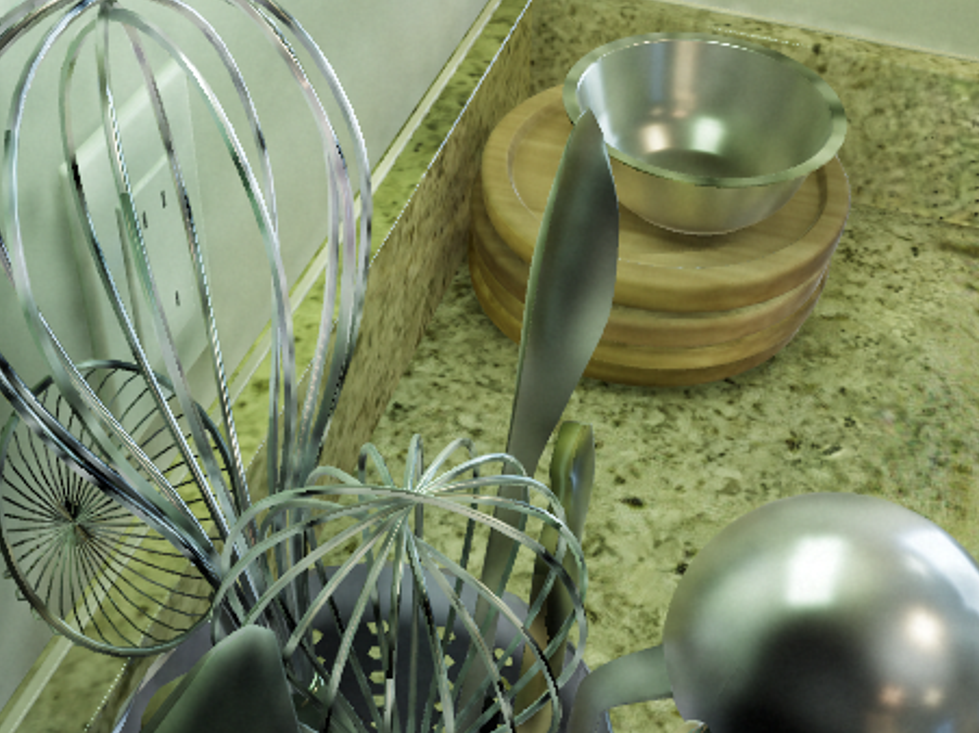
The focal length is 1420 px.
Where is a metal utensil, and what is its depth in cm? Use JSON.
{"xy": [567, 256], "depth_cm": 38.5}
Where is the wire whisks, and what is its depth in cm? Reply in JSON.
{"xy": [133, 495], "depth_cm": 32.0}
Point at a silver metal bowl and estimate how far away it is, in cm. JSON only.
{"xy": [684, 137], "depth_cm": 74.9}
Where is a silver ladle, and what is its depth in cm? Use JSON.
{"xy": [786, 645], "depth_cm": 31.3}
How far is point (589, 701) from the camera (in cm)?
34.3
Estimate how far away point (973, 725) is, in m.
0.316
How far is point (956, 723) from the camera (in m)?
0.313
